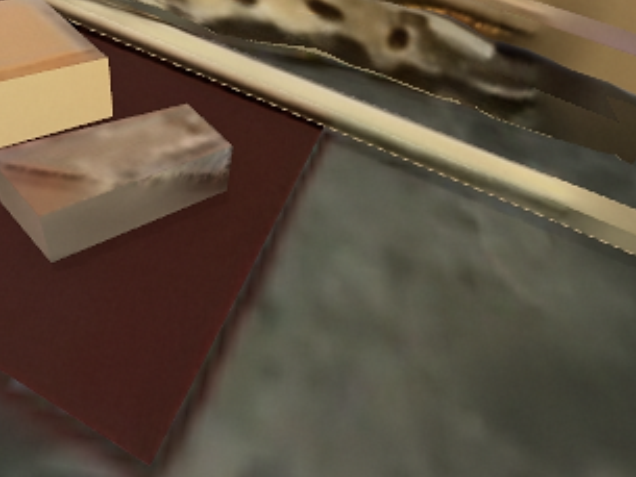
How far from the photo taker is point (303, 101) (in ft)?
0.441

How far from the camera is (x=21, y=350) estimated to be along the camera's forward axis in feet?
0.276

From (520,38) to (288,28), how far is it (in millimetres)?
67

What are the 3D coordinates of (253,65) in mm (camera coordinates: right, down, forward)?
(-18, -47, 141)

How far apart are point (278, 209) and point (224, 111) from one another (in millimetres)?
35

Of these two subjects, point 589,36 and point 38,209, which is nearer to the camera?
point 38,209

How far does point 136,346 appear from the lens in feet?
0.294

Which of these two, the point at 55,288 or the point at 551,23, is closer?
the point at 55,288

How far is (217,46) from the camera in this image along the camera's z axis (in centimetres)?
14.4

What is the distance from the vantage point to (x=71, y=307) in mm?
91

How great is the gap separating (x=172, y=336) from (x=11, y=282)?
0.031 meters

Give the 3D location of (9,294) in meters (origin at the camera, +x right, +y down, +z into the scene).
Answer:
(-0.055, 0.010, 0.090)

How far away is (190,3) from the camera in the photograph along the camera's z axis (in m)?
0.140

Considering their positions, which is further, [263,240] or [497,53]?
[497,53]

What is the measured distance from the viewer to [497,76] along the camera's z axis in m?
0.153

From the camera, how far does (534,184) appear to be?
0.134 meters

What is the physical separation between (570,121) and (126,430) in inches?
5.53
